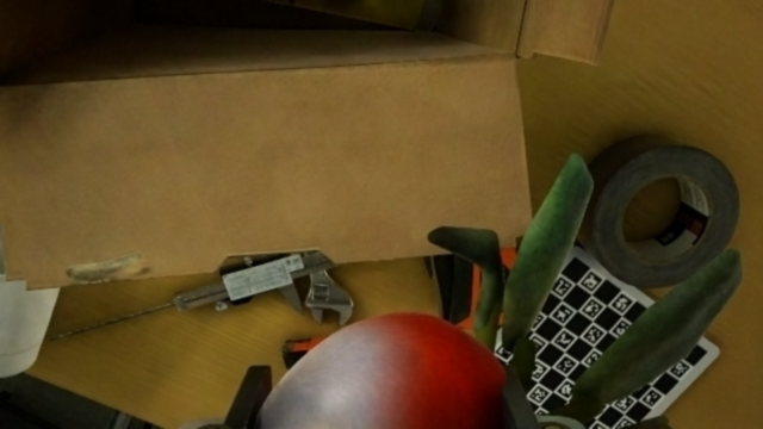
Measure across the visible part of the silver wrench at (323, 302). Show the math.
Physical size: about 3.6 cm
Edge pixels: (312, 314), (340, 286)
Size in pixels = sqrt((340 - 312)^2 + (314 - 286)^2) = 40 px
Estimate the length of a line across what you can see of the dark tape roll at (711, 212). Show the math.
Physical size: about 13.0 cm
Edge pixels: (647, 288), (671, 137)
Size in pixels = sqrt((671 - 647)^2 + (288 - 137)^2) = 153 px
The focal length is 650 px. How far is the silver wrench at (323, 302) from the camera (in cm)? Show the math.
Distance = focal length * physical size / size in pixels = 650 * 3.6 / 40 = 58.5 cm
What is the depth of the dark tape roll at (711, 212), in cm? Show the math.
Distance = focal length * physical size / size in pixels = 650 * 13.0 / 153 = 55.2 cm
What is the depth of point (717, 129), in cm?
56.1
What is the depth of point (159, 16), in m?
0.482
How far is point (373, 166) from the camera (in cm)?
28.6
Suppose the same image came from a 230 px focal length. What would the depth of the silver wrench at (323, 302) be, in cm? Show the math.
Distance = focal length * physical size / size in pixels = 230 * 3.6 / 40 = 20.7 cm
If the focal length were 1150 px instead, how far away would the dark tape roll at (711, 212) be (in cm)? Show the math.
Distance = focal length * physical size / size in pixels = 1150 * 13.0 / 153 = 97.7 cm
